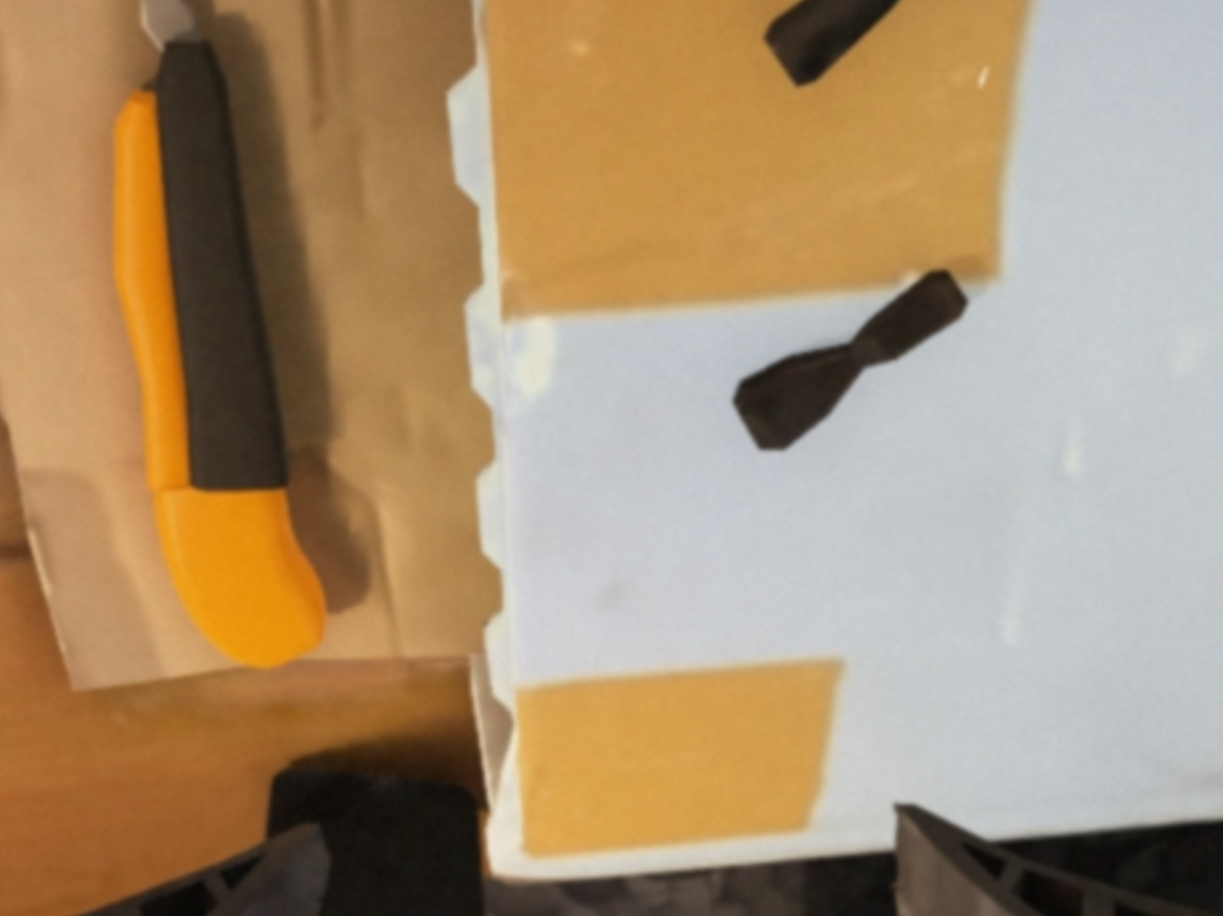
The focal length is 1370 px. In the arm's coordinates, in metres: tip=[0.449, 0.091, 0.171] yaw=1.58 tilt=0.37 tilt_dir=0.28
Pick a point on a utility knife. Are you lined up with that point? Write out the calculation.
Utility knife: at (189, 154)
Spot straight below the gripper: (516, 311)
Gap right in the image ≈ -0.057 m
Gap up in the image ≈ 0.008 m
Image right, in the arm's axes = (cos(yaw), sin(yaw)) = (cos(1.58), sin(1.58)) = (-0.009, 1.000)
Image up, in the arm's axes = (-sin(yaw), cos(yaw)) = (-1.000, -0.009)
Move = gap right × image right + gap up × image up = -0.057 × (-0.009, 1.000) + 0.008 × (-1.000, -0.009) = (-0.007, -0.057) m
Goal = tip + move = (0.449, 0.091) + (-0.007, -0.057) = (0.442, 0.034) m
Length of the move = √((-0.007)² + (-0.057)²) = 0.057 m
Lined up (within 0.02 m)? 0.057 ≥ 0.02, so no
